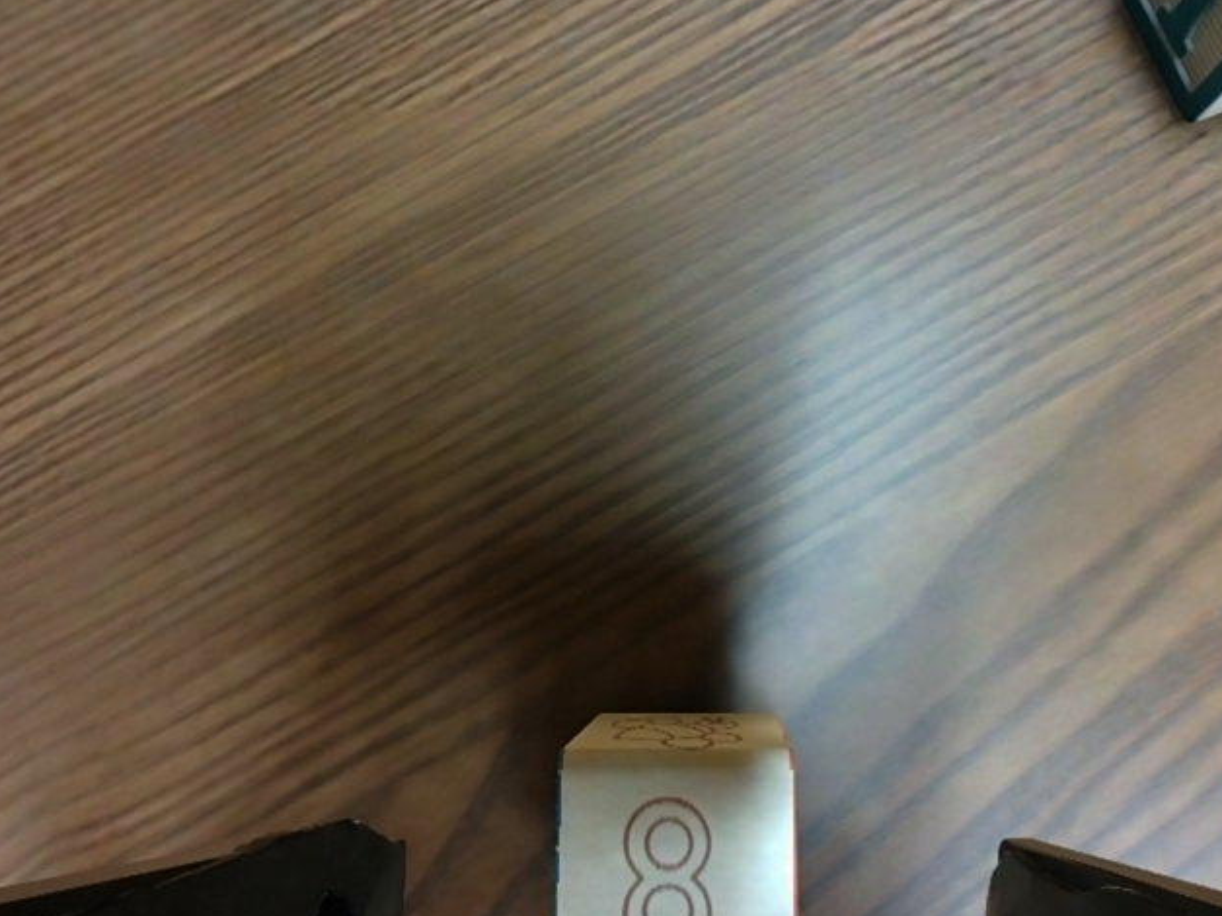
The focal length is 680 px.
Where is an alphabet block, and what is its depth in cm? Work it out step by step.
Pixel: (667, 897)
Endpoints: (555, 855), (797, 855)
Apparent size = 797 - 555 = 242 px
Real size ~ 3.0 cm
Distance = focal length * real size / apparent size = 680 * 3.0 / 242 = 8.4 cm
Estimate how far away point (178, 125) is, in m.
0.130
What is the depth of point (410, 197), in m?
0.127
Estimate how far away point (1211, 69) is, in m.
0.117
